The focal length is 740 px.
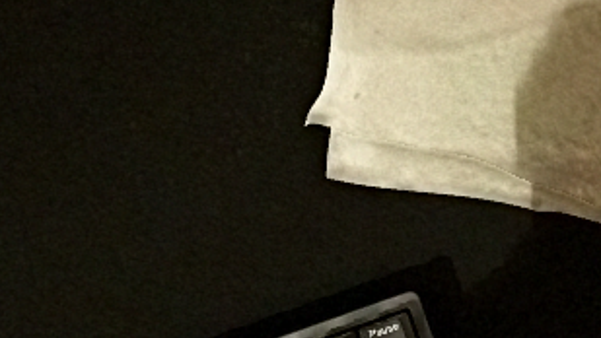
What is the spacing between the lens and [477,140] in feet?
0.93

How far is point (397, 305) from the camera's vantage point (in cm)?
25.4

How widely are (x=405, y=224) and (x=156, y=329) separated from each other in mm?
103

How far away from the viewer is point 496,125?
0.28m

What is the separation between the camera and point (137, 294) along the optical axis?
0.983ft

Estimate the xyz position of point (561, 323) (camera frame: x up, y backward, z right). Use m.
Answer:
(-0.058, -0.267, 0.099)

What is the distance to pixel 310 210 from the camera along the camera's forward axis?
295 millimetres

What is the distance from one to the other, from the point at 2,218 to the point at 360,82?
0.15 metres

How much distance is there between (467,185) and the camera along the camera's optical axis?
284mm

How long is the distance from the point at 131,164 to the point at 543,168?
161 mm

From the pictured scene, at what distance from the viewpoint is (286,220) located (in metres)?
0.30

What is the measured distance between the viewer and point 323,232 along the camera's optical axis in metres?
0.29

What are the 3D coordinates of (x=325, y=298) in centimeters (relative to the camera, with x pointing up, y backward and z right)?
(-5.0, -28.6, 1.0)

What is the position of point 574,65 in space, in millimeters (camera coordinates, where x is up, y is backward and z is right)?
(41, -283, 107)

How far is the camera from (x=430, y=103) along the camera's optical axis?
0.947 feet
